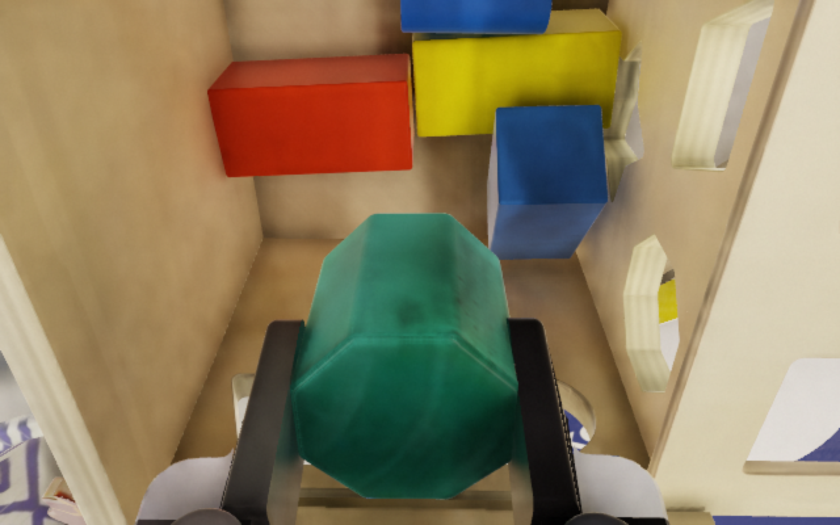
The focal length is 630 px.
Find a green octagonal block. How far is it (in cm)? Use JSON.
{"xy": [403, 406], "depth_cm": 10.3}
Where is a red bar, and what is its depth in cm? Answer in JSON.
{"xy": [252, 106], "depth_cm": 18.6}
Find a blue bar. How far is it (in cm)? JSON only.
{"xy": [565, 141], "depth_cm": 17.3}
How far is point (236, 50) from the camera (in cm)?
20.6
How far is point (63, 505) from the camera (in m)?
0.301
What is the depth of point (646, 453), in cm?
16.1
